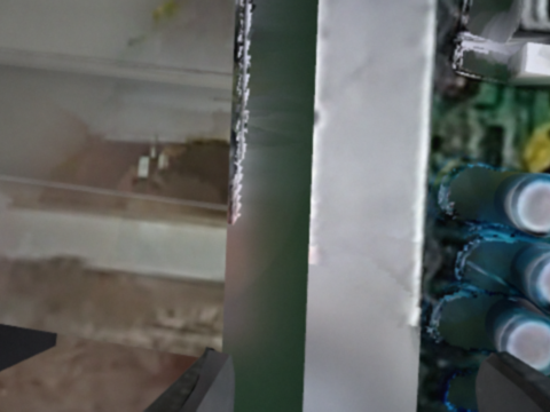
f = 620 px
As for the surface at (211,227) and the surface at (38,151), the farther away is the surface at (38,151).
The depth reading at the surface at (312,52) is 18.8 cm.
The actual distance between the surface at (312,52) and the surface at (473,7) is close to 4.9 cm.
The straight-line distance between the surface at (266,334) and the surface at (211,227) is 10.0 cm.
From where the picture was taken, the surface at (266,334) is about 19.6 cm away.
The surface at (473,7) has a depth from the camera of 18.0 cm.
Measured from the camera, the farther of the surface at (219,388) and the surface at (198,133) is the surface at (198,133).
